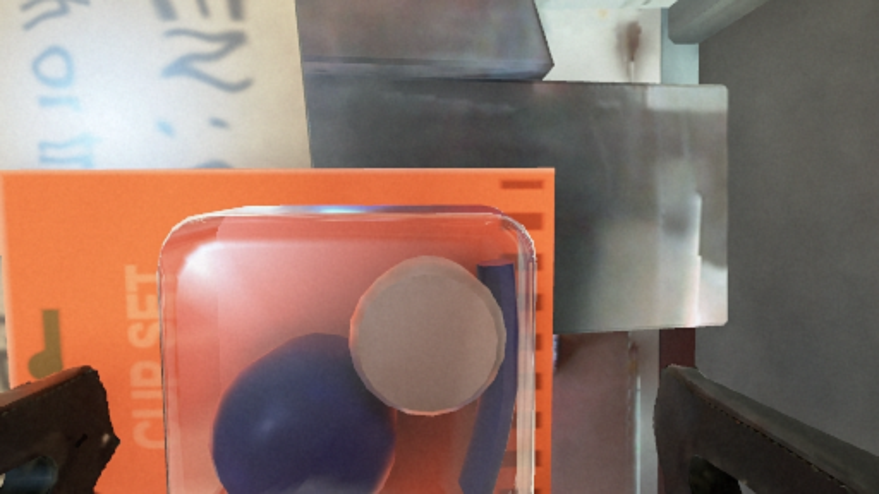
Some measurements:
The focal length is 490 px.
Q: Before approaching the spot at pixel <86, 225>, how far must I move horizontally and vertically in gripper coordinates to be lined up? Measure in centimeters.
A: Shift 6.6cm left and 1.8cm up.
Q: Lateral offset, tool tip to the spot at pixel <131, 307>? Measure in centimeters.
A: It comes to 5.8cm left.
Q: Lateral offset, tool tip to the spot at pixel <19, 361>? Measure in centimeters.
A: It comes to 8.2cm left.
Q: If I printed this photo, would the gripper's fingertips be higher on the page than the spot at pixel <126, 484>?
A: Yes.
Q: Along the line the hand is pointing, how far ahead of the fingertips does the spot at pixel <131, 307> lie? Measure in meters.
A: Close to 0.027m.
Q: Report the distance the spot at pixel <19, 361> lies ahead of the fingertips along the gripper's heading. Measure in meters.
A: Around 0.023m forward.
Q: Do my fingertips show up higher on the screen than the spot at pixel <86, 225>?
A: No.
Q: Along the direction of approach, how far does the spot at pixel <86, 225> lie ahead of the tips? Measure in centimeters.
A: About 3.3cm, forward only.
